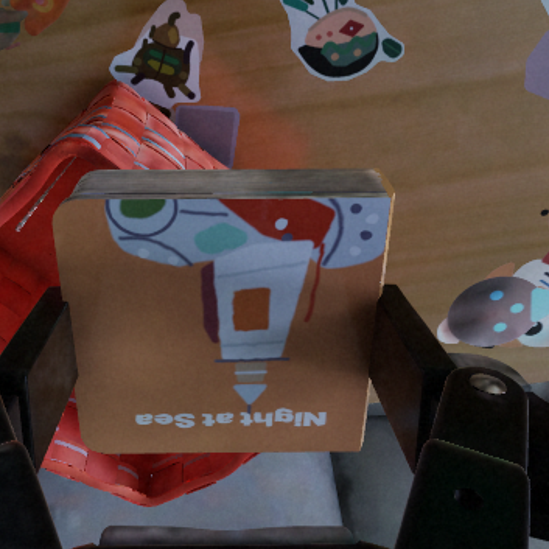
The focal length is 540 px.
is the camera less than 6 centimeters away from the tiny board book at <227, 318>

no

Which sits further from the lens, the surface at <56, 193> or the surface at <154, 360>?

the surface at <56, 193>

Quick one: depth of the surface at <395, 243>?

around 27.9 centimeters

